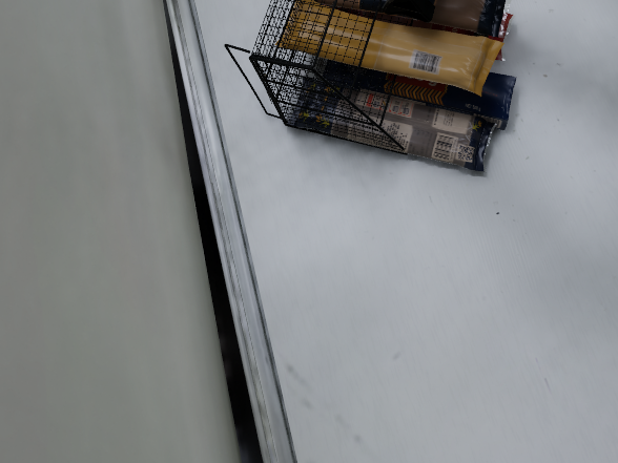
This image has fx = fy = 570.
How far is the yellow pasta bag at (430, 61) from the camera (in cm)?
80.9
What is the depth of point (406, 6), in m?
0.747
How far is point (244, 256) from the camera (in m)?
0.854
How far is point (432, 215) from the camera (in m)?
0.810
